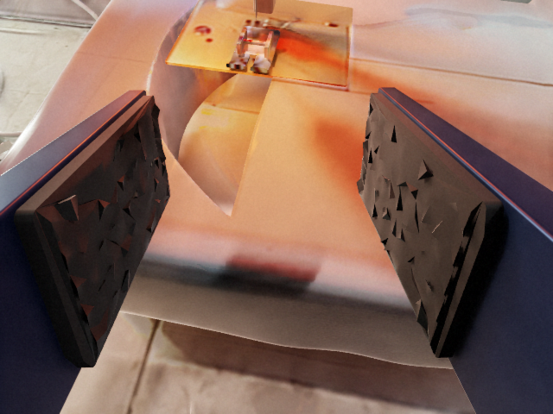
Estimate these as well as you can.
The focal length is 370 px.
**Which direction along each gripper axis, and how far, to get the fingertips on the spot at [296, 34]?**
right 15mm, up 15mm and forward 95mm

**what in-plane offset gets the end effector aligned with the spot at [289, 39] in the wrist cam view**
right 11mm and up 13mm

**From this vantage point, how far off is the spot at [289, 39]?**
161mm

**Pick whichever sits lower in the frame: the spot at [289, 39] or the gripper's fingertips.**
the gripper's fingertips

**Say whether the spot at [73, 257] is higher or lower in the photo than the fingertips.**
lower

